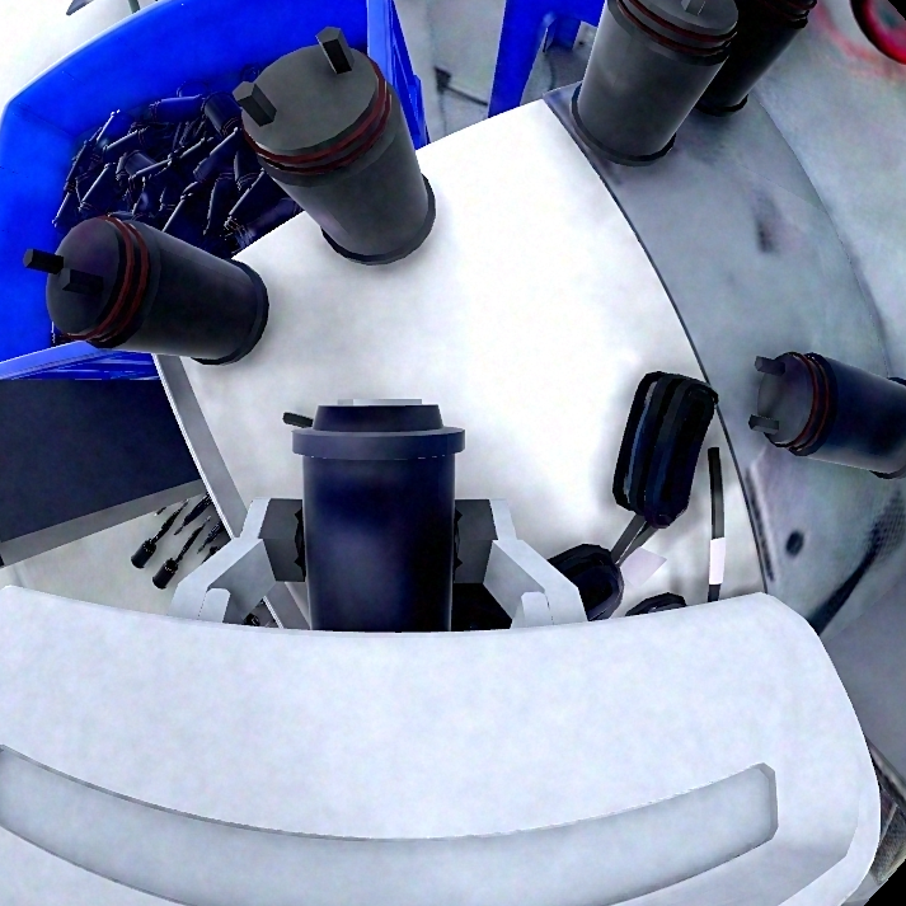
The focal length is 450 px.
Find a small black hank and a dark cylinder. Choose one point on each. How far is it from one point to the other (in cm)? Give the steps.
Small black hank: pixel (685, 408), depth ≈ 13.0 cm
Dark cylinder: pixel (390, 511), depth ≈ 10.2 cm
Difference in the image plane ≈ 10.1 cm
Depth difference = 13.0 - 10.2 = 2.8 cm
Straight-line distance = √(difference in the image plane² + depth difference²) = √(10.1² + 2.8²) = 10.5 cm
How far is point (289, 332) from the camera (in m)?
0.181
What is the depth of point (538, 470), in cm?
16.9
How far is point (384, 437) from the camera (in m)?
0.098
